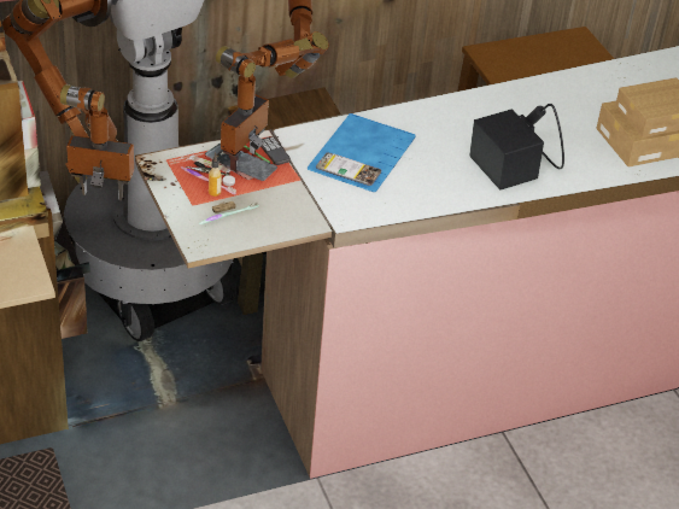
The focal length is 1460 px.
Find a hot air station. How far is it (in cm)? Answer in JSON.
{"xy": [509, 140], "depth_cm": 378.1}
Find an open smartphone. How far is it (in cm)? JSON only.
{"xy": [346, 167], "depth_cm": 385.0}
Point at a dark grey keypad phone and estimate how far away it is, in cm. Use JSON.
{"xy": [271, 147], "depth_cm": 389.1}
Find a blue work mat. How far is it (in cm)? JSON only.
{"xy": [380, 154], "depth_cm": 390.9}
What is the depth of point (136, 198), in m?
4.475
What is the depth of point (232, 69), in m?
3.653
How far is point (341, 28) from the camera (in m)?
5.047
